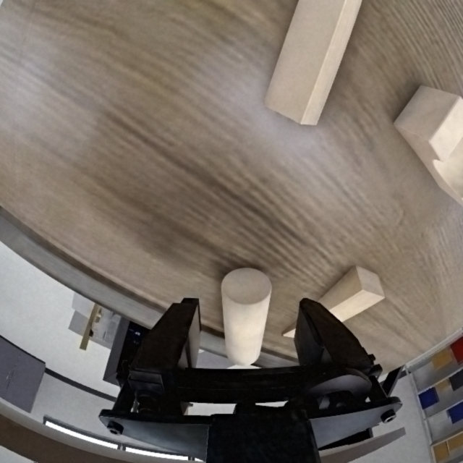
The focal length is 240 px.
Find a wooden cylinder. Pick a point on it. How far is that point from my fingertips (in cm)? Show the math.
Where the fingertips would meet: at (248, 319), depth ~ 11.6 cm
Wooden cylinder: at (244, 343), depth ~ 15.2 cm
Ahead = object depth - fingertip depth = 15.2 - 11.6 = 3.6 cm
Right of the fingertips ~ 0.1 cm
Down from the fingertips ~ 3.2 cm
Total distance = sqrt(ahead**2 + right**2 + down**2) = sqrt(3.6**2 + 0.1**2 + 3.2**2) = 4.8 cm
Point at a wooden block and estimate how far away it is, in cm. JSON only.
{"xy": [359, 294], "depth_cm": 13.9}
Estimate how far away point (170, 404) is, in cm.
7.1
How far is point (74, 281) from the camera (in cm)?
16.0
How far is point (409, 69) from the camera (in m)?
0.074
